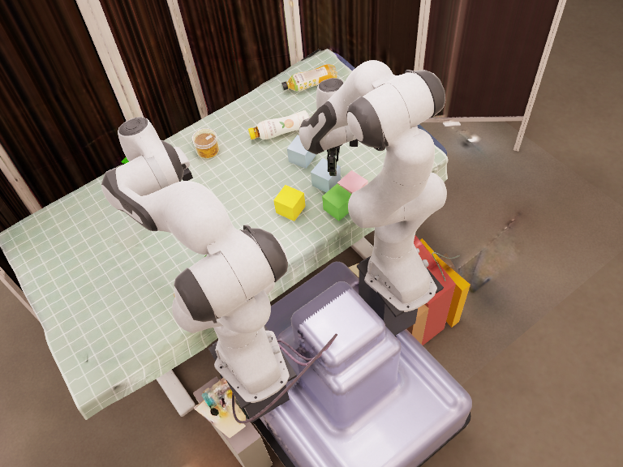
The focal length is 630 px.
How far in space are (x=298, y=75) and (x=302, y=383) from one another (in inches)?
43.26

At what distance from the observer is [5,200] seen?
2275 mm

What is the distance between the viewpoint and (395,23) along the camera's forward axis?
2476 millimetres

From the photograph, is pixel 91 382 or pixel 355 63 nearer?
pixel 91 382

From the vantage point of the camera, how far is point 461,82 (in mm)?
2723

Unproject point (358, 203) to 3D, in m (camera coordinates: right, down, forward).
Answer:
(0.118, -0.074, 1.553)

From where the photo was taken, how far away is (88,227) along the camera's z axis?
6.688 ft

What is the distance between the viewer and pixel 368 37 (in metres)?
2.52

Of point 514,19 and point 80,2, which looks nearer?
point 80,2

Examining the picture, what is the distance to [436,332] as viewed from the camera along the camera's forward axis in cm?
252.2

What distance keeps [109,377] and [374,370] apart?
2.438 feet

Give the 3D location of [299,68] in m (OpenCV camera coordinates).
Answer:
(-0.045, -0.636, 2.409)

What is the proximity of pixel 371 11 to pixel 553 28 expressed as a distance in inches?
28.78

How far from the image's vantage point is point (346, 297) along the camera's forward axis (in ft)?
5.92

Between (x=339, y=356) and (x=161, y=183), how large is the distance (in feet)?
2.25

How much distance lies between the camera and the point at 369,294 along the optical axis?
1.97m

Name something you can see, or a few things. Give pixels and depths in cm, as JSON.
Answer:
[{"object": "orange drink bottle", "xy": [295, 83], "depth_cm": 229.0}, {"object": "green cube", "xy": [333, 202], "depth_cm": 195.1}, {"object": "yellow cube", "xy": [290, 208], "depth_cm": 195.3}, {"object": "white drink bottle", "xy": [281, 126], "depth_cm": 217.5}]

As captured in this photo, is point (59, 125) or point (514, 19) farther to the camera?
point (514, 19)
